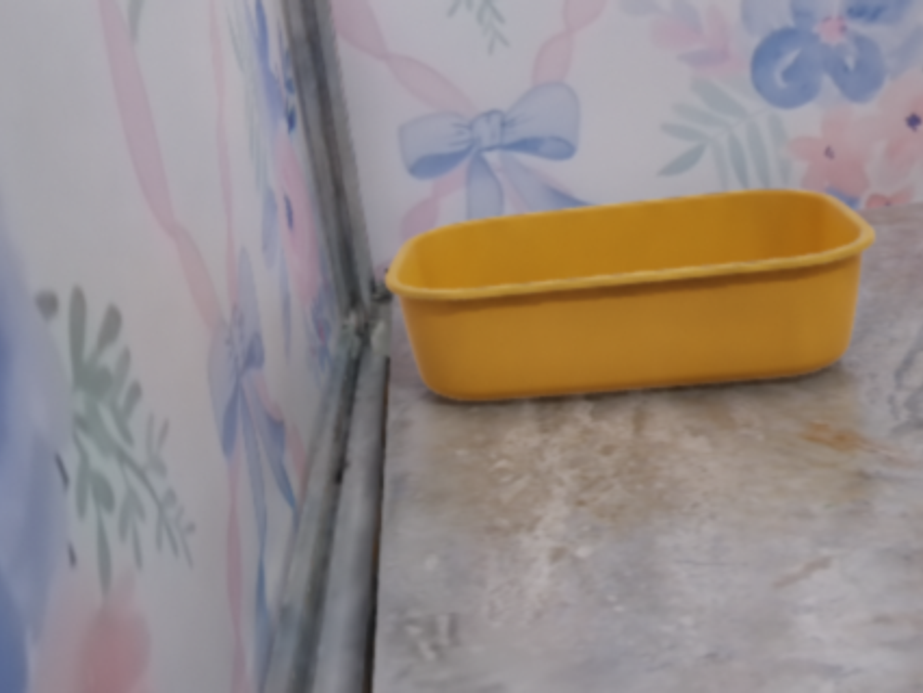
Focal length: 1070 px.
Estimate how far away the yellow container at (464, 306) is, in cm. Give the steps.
Actual size ≈ 22.0 cm
Edges: (403, 313), (859, 275)
Apparent size = √((859 - 403)² + (313 - 275)²) = 458 px
Distance from the camera = focal length · actual size / apparent size = 1070 · 22.0 / 458 = 51.4 cm
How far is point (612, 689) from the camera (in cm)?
32.5
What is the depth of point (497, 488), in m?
0.463
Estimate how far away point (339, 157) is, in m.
0.822
